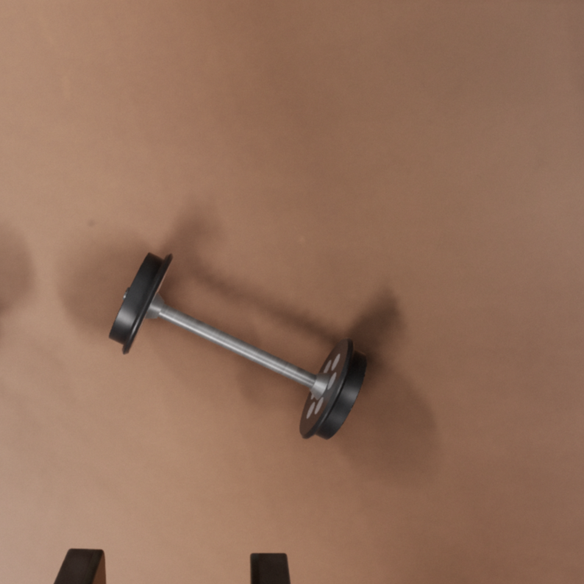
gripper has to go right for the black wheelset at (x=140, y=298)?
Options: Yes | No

No

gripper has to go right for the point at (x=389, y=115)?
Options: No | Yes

Yes

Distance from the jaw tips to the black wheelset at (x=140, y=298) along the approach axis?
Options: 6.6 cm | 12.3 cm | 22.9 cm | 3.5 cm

22.9 cm

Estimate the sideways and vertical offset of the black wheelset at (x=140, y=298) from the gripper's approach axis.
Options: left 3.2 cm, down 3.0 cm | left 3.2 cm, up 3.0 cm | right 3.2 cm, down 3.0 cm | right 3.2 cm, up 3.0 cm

left 3.2 cm, up 3.0 cm

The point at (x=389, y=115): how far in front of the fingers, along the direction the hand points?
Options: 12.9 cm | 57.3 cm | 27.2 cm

27.2 cm

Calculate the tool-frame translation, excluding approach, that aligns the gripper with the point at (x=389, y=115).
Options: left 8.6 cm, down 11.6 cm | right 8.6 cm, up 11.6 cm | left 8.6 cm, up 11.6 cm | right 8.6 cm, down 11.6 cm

right 8.6 cm, up 11.6 cm

